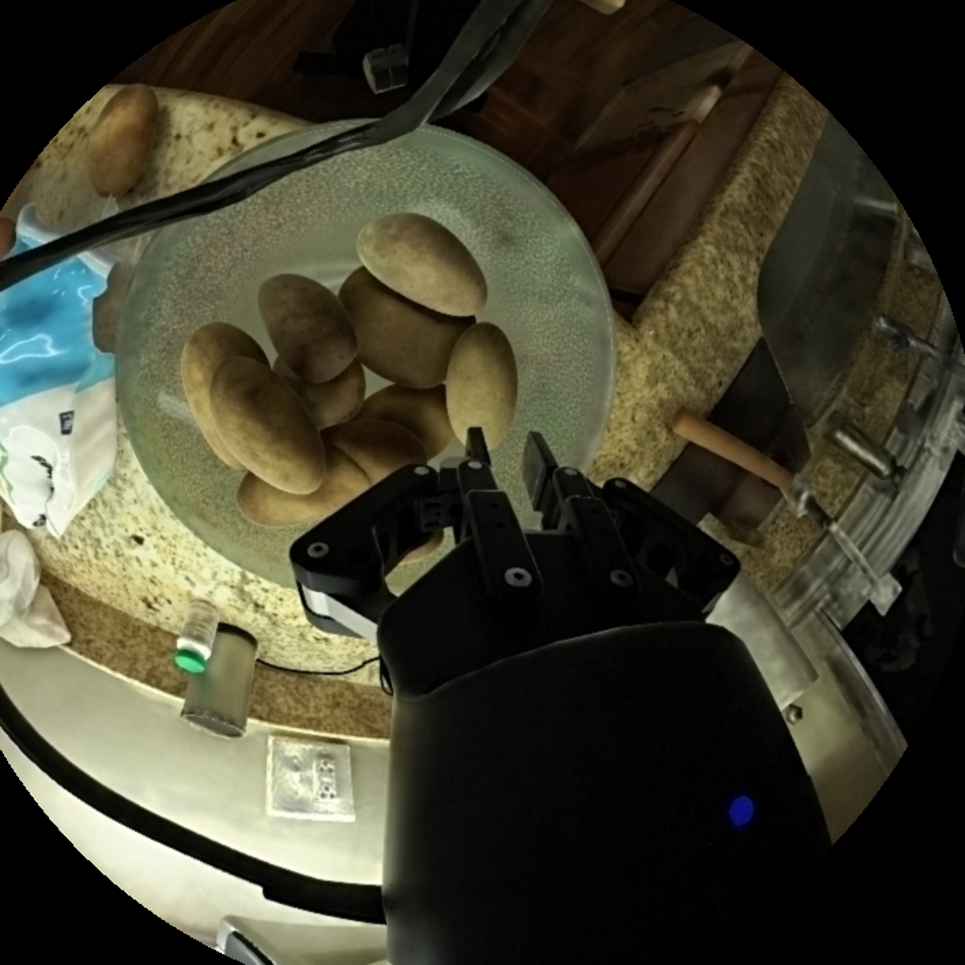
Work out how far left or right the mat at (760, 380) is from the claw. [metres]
right by 0.360 m

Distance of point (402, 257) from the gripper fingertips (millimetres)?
110 mm

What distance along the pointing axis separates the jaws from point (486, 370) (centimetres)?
5.4 cm

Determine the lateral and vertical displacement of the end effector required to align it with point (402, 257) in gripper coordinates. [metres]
left by 0.048 m; up by 0.089 m

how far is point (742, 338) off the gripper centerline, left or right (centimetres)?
right by 30.7 cm

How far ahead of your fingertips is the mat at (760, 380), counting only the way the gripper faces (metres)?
0.180 m

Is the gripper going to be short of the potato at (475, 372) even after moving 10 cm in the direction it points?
no

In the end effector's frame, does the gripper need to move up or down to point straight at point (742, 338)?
up

